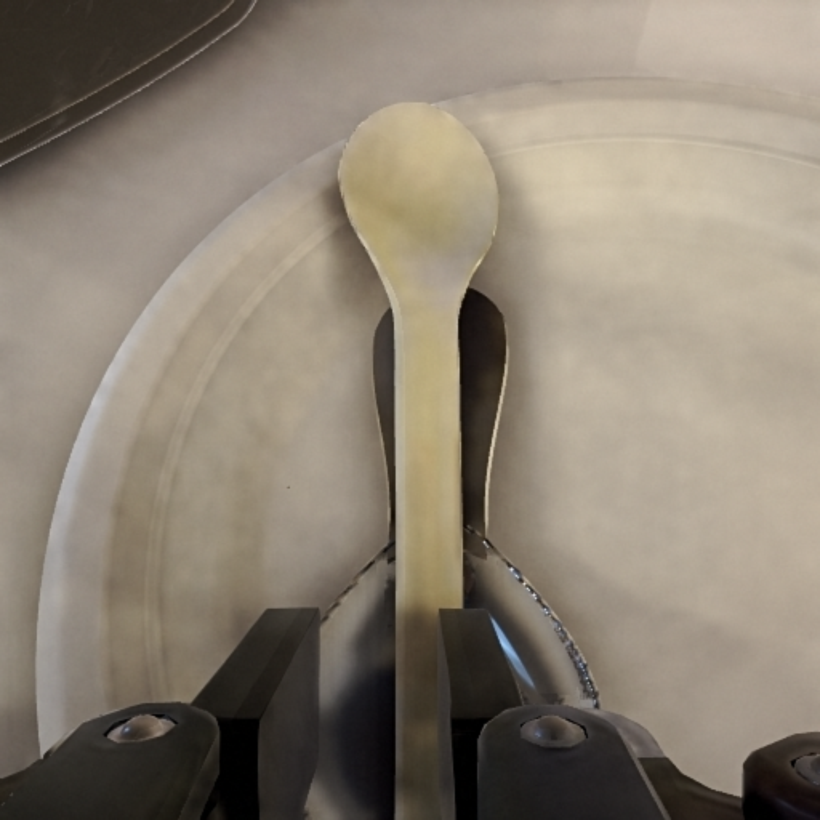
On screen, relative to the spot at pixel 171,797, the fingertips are higher.
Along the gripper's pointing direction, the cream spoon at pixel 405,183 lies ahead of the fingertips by 0.07 m.
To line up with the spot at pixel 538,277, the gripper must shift right.
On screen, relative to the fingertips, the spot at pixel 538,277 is higher.
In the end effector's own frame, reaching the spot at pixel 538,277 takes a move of 0.04 m right, 0.07 m up and 0.07 m forward.
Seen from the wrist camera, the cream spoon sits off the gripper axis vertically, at 0.09 m up.
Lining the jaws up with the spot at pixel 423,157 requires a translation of 0.01 m right and 0.10 m up.
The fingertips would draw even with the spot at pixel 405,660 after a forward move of 0.01 m.
